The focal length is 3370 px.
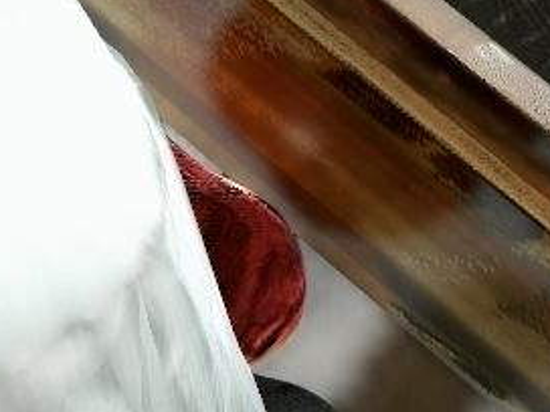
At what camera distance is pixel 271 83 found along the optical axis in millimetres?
1443

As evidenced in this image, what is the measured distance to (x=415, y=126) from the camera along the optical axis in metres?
1.36

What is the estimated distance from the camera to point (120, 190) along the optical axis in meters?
0.75

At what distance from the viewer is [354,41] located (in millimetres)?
1391

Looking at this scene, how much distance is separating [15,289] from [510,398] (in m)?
0.73

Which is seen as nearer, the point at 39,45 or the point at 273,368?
the point at 39,45

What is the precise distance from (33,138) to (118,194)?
0.02 meters

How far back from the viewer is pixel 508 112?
1.32 meters

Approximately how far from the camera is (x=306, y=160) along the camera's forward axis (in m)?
1.46

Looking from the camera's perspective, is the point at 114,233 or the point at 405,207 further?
the point at 405,207

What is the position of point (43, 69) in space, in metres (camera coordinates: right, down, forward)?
(-0.052, -0.031, 0.762)

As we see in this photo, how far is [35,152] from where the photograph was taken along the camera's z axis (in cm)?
74.6

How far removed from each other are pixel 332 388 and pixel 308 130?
0.11m

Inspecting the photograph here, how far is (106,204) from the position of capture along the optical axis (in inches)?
29.30

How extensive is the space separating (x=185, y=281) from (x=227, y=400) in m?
0.05

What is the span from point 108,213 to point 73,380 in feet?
0.12

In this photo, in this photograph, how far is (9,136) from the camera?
748mm

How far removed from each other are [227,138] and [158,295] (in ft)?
2.49

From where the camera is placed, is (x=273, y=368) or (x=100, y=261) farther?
(x=273, y=368)

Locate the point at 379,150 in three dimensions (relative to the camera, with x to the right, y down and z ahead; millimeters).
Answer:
(43, -23, 1401)

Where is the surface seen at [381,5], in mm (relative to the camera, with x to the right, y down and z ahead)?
(43, -81, 1355)
